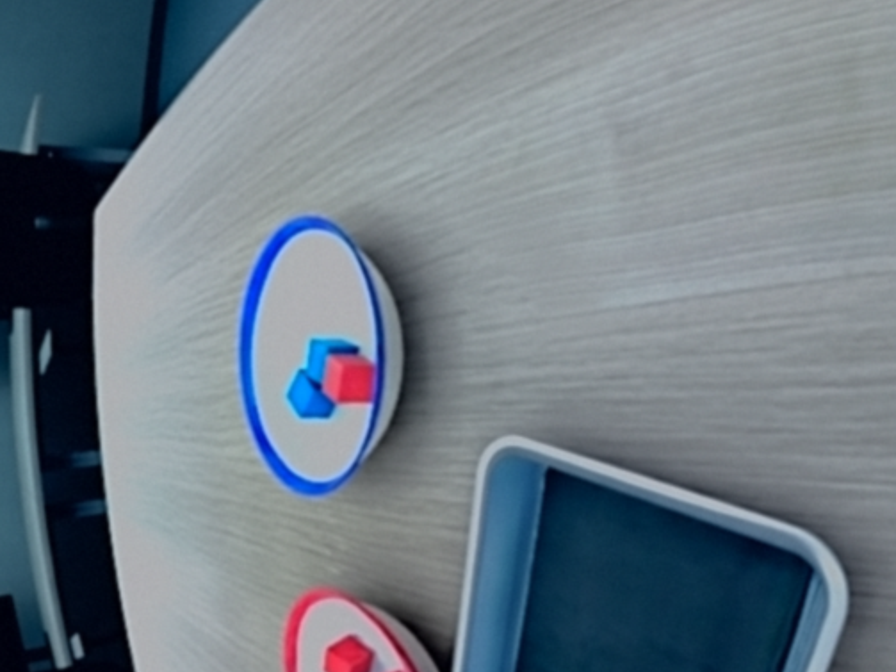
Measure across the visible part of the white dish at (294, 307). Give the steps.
Physical size ~ 13.6 cm
Opposite edges: (320, 217), (320, 495)
Apparent size = 495 - 217 = 278 px
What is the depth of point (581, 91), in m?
0.220
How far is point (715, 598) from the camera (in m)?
0.196
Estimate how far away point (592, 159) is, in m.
0.221
